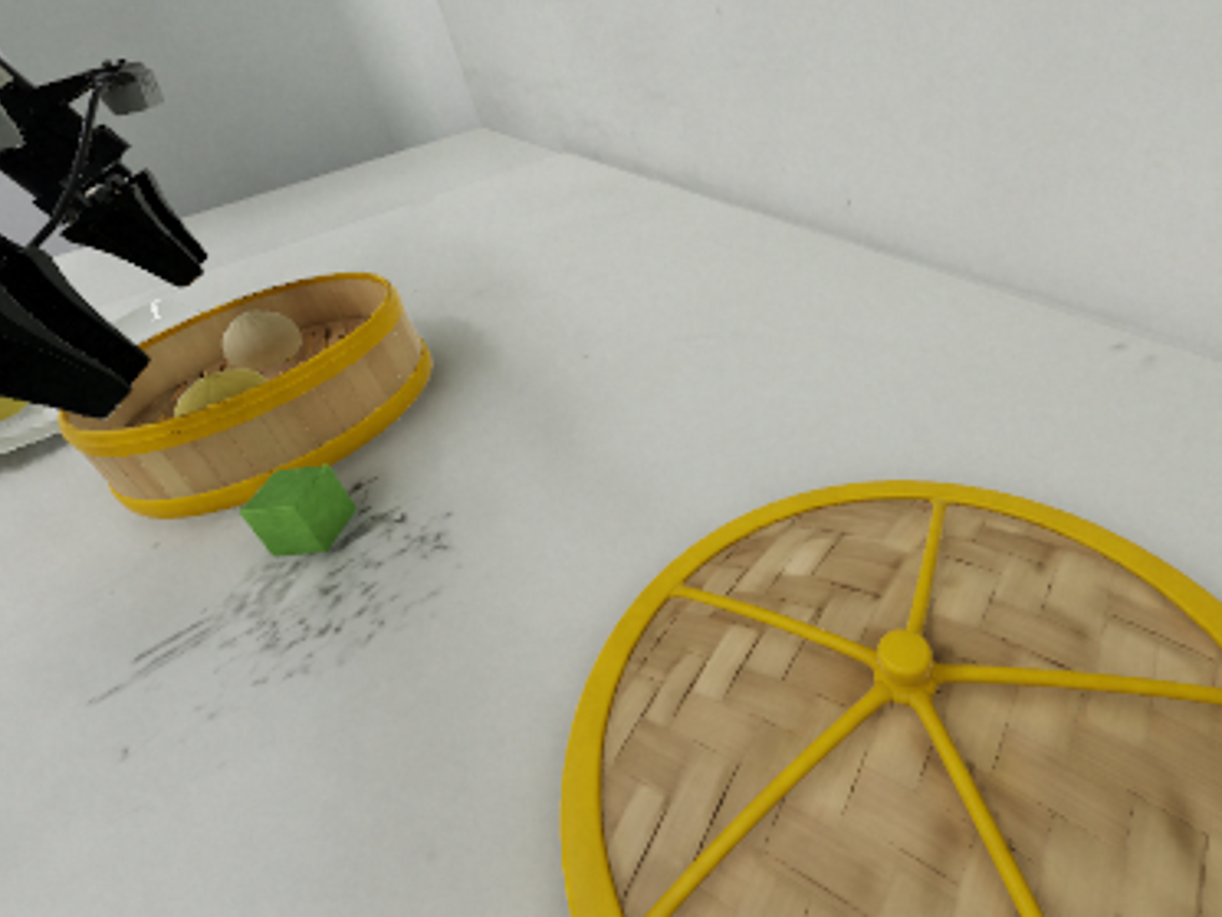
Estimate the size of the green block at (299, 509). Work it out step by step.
True size ≈ 5.1 cm
Edge pixels: (273, 475), (330, 548)
Size in the image = sqrt((330 - 273)^2 + (548 - 475)^2) = 93 px
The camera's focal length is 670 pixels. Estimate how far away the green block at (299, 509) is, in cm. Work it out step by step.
Depth = focal length * true size / size in the image = 670 * 5.1 / 93 = 36.7 cm
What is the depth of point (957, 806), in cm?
16.5
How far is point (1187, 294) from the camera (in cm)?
33.7
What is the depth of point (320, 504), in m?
0.352
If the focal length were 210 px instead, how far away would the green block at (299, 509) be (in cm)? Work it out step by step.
Depth = focal length * true size / size in the image = 210 * 5.1 / 93 = 11.5 cm
